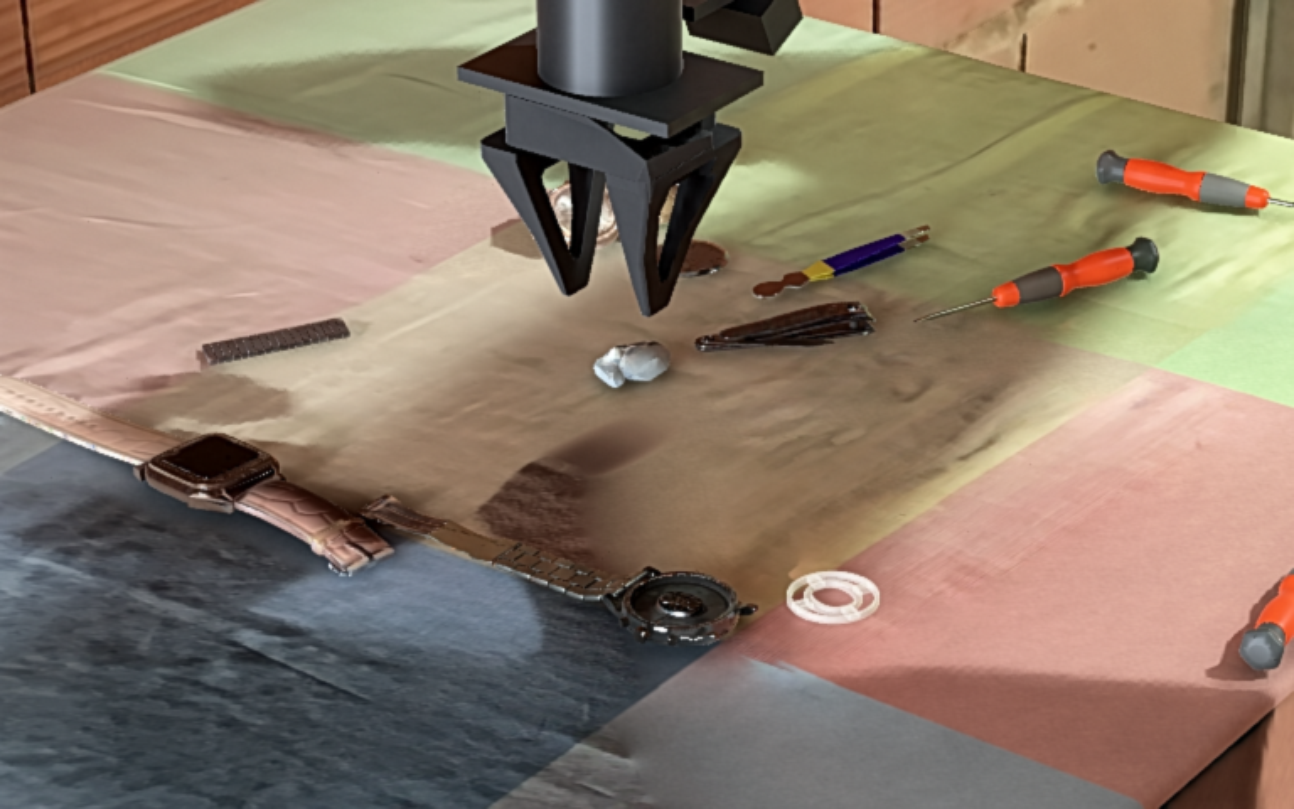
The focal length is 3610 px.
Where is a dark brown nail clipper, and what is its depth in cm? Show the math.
Location: (782, 329)
Opposite edges: (697, 349), (870, 315)
Size in pixels = sqrt((870 - 697)**2 + (349 - 315)**2) = 176 px
True size ~ 7.9 cm
Distance = focal length * true size / size in pixels = 3610 * 7.9 / 176 = 162.0 cm
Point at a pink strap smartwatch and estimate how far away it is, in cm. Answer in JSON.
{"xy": [203, 460], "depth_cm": 147.5}
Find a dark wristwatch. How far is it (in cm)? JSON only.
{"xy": [671, 617], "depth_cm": 137.1}
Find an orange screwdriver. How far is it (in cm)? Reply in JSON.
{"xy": [1271, 629], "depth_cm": 134.1}
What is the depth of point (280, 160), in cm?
178.4
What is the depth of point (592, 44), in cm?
138.4
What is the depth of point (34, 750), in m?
1.308
